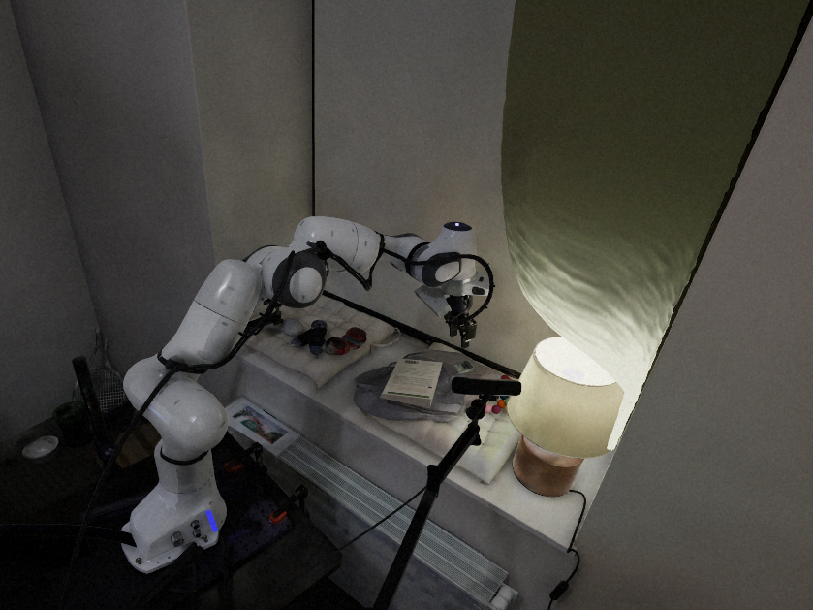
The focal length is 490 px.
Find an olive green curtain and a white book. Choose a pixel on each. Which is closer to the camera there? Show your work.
Olive green curtain: at (624, 226), depth ~ 90.0 cm
White book: at (422, 384), depth ~ 137.0 cm
Comparison: 90.0 < 137.0
Answer: olive green curtain
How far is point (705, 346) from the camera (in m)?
0.79
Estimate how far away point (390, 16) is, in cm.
136.1
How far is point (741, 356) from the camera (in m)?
0.77
